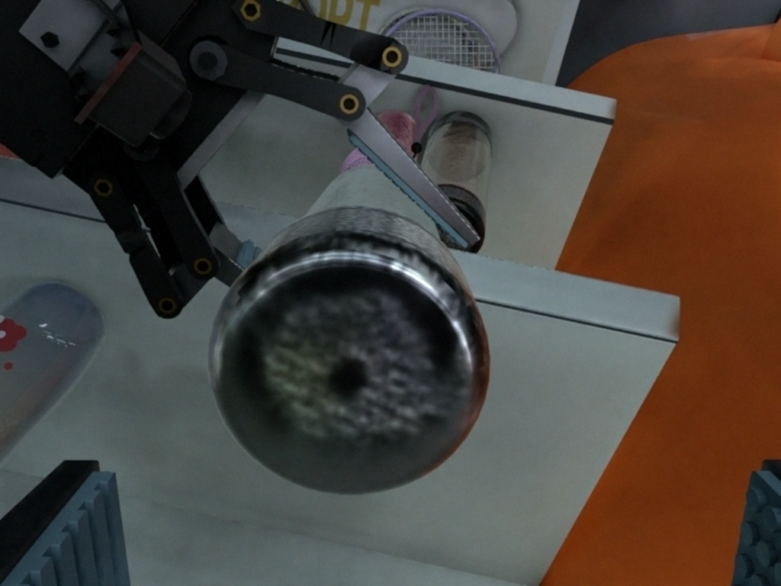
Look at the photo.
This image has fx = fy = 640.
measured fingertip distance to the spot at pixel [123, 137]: 13cm.
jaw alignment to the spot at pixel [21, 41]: 12cm left / 8cm up.
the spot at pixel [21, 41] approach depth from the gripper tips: 11cm.
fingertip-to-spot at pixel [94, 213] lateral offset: 20cm left.
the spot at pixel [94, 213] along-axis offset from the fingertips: 32cm.
